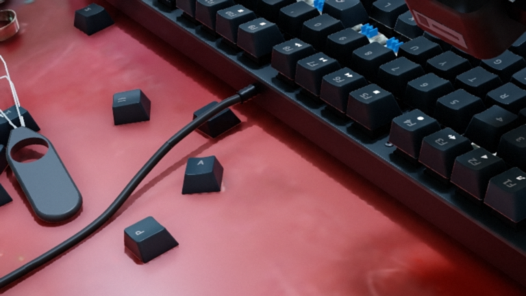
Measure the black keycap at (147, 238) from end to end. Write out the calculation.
True span ≈ 1.8 cm
Endpoints: (138, 221), (158, 256)
Span in pixels = √((158 - 138)² + (256 - 221)²) = 40 px
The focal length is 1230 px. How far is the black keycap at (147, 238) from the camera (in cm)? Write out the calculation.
Distance = focal length × true span / span in pixels = 1230 × 1.8 / 40 = 55.4 cm
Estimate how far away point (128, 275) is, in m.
0.522
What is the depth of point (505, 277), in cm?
48.7
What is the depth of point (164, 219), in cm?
55.0
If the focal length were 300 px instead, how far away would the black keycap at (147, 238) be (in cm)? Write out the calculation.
Distance = focal length × true span / span in pixels = 300 × 1.8 / 40 = 13.5 cm
